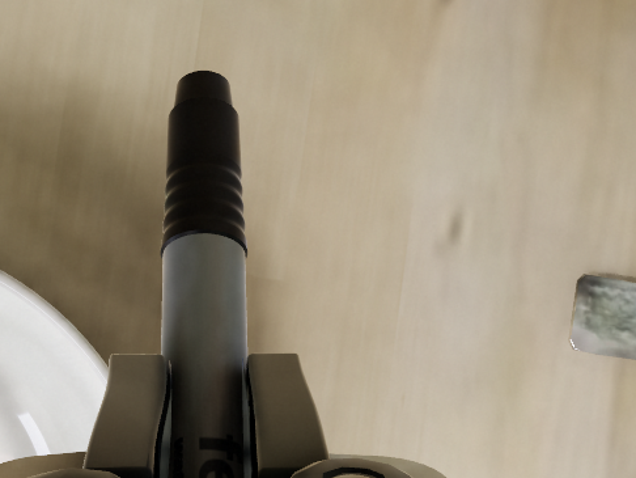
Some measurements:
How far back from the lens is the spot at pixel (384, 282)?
11.7 in.
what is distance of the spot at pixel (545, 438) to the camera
12.2 in.
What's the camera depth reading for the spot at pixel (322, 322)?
11.5 in.
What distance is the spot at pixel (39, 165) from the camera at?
10.7 in.
